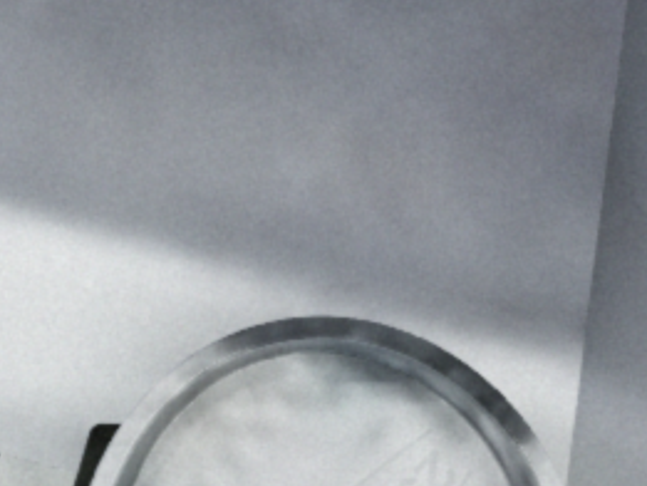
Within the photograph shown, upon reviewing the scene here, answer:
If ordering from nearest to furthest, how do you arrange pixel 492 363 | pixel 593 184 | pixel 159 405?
1. pixel 159 405
2. pixel 492 363
3. pixel 593 184

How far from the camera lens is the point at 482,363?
0.23 metres

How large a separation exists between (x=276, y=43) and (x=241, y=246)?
6.8 centimetres

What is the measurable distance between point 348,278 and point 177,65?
0.08m

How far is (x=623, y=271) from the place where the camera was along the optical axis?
23.0cm

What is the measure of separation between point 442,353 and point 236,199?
0.425ft

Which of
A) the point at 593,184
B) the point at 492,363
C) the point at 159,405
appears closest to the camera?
the point at 159,405

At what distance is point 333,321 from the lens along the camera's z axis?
0.11 metres

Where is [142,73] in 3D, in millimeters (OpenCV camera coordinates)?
(-56, -52, 231)

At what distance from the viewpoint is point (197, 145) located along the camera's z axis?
0.753 feet

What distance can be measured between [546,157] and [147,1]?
0.14 meters

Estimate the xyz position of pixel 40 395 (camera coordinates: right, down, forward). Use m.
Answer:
(-0.076, 0.041, 0.203)

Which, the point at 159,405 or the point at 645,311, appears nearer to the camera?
the point at 159,405

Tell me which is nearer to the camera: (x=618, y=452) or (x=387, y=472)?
(x=387, y=472)

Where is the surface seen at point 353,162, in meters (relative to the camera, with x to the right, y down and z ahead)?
(0.009, -0.025, 0.239)

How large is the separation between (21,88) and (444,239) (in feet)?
0.45

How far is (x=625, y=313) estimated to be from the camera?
8.78 inches

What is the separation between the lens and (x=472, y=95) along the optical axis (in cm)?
25.3

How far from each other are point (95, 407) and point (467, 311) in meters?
0.11

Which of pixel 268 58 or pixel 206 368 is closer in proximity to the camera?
pixel 206 368

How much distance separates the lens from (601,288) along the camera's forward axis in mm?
240

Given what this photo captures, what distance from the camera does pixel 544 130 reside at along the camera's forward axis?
0.839 ft

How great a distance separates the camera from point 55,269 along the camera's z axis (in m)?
0.21
